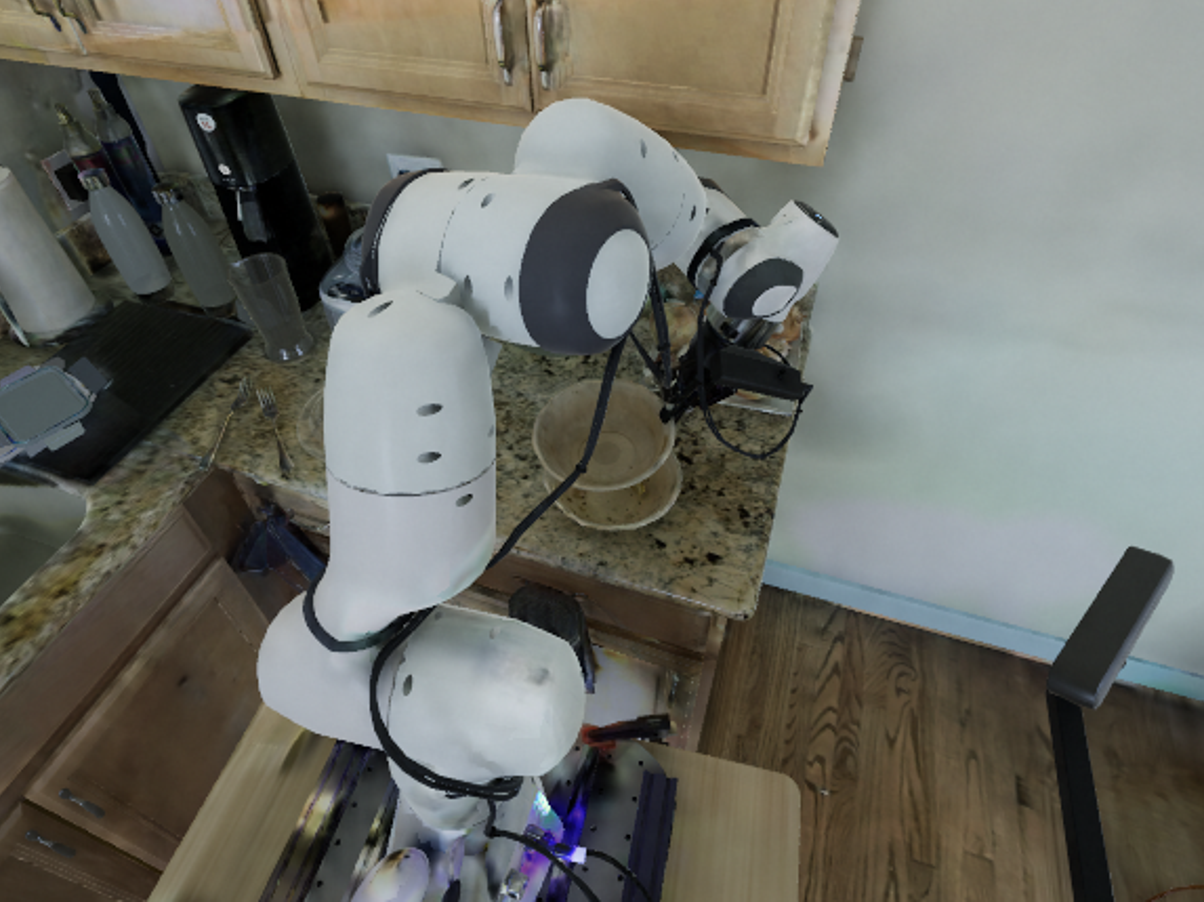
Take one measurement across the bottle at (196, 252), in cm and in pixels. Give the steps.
Physical size ~ 28.0 cm
Edges: (162, 183), (228, 316)
Size in the image = sqrt((228 - 162)**2 + (316 - 183)**2) = 148 px
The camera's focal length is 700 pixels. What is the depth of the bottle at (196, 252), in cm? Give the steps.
Depth = focal length * physical size / size in the image = 700 * 28.0 / 148 = 132.4 cm
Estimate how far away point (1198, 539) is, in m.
1.44
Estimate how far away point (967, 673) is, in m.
1.81
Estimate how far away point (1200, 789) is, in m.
1.61
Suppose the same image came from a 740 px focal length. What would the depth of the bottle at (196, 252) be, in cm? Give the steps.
Depth = focal length * physical size / size in the image = 740 * 28.0 / 148 = 140.0 cm
